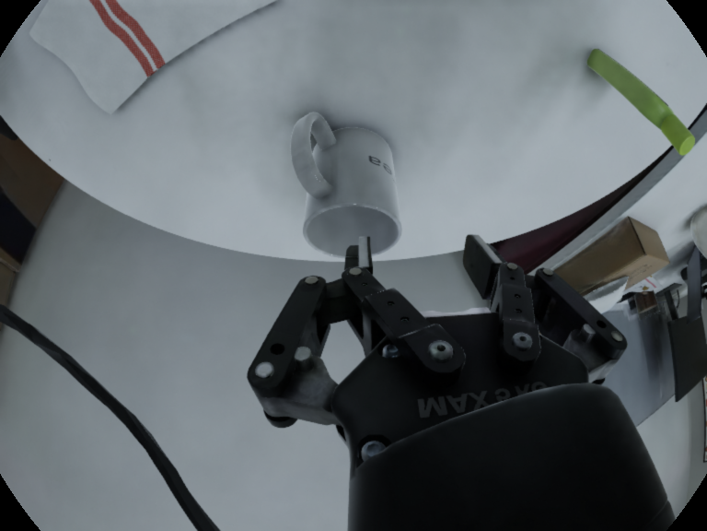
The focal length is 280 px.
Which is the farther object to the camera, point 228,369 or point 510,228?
point 228,369

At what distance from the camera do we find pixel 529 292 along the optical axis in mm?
93

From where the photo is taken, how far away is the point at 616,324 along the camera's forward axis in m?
0.791

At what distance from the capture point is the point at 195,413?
1.687ft

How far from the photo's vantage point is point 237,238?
409 mm

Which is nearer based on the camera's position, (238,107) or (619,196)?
(238,107)

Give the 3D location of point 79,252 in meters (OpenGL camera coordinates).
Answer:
(-0.886, 0.043, -0.608)

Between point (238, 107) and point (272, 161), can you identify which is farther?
point (272, 161)

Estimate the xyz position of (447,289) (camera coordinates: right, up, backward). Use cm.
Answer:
(27.0, -6.7, -77.7)

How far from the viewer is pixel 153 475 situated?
16.26 inches

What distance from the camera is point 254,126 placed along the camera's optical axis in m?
0.235

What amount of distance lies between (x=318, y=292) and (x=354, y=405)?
0.051m

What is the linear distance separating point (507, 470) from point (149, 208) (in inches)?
17.75

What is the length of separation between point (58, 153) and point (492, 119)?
521 millimetres

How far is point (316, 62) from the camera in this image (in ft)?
0.596

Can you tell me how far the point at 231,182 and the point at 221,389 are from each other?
0.484 m

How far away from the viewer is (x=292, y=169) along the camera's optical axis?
0.289 metres
